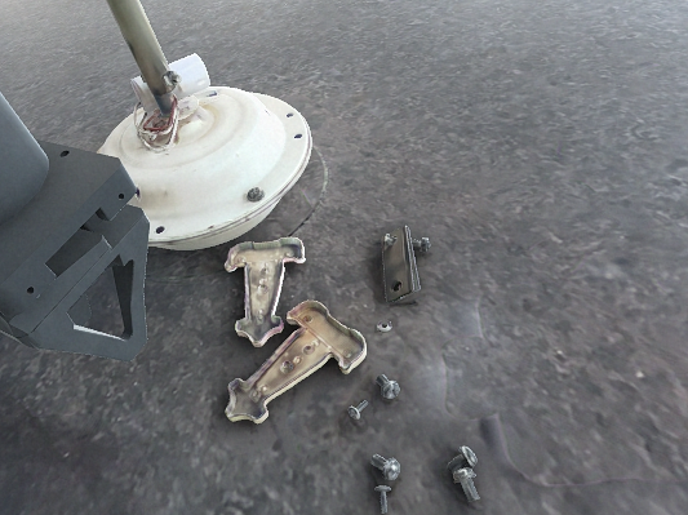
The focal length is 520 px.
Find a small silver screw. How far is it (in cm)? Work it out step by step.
Position in the image: (393, 466)
Opposite edges: (375, 454), (397, 476)
Span in the image = √((397 − 375)² + (476 − 454)²) = 31 px
Physical span ≈ 1.5 cm
Depth = focal length × physical span ÷ span in the image = 520 × 1.5 ÷ 31 = 25.2 cm
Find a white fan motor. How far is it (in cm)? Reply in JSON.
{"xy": [217, 164], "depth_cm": 35.8}
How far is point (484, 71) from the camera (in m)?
0.51
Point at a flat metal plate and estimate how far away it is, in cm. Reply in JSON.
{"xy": [395, 251], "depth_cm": 36.2}
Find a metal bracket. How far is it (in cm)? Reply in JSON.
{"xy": [253, 396], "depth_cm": 30.7}
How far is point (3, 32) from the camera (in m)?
0.88
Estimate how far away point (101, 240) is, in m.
0.20
